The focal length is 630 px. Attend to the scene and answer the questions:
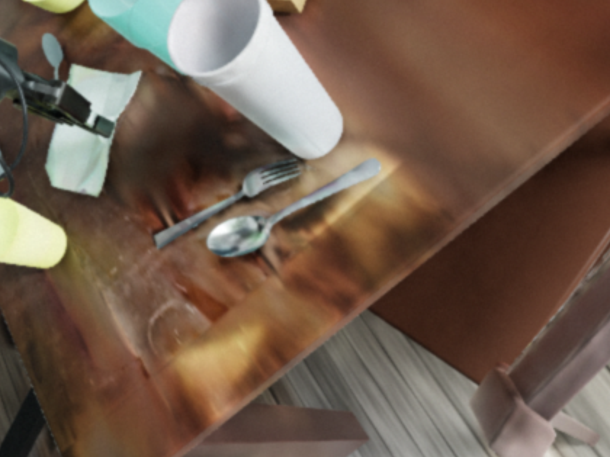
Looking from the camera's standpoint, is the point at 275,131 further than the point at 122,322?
No

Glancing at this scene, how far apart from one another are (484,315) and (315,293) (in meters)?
0.32

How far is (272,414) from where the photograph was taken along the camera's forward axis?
1.00 meters

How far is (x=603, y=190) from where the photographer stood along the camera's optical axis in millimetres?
835

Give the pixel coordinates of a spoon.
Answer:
(244, 232)

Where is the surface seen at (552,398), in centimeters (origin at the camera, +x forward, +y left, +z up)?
(35.1, -14.3, -9.8)

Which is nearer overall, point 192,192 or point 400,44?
point 400,44

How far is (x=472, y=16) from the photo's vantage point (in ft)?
2.16

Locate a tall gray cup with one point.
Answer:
(246,54)

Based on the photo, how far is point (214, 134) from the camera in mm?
760

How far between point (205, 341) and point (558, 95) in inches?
17.07

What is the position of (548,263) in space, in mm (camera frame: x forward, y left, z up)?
(837, -328, -48)

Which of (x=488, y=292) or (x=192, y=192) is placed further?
(x=488, y=292)

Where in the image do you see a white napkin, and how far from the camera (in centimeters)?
[77, 150], 84.8 centimeters

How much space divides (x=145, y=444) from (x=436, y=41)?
531 millimetres

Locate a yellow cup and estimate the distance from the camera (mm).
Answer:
[16,240], 732 mm

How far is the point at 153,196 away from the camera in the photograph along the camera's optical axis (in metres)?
0.77

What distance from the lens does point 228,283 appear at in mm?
691

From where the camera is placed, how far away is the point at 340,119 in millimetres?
678

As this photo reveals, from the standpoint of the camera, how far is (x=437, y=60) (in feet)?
2.17

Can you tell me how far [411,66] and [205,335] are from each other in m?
0.36
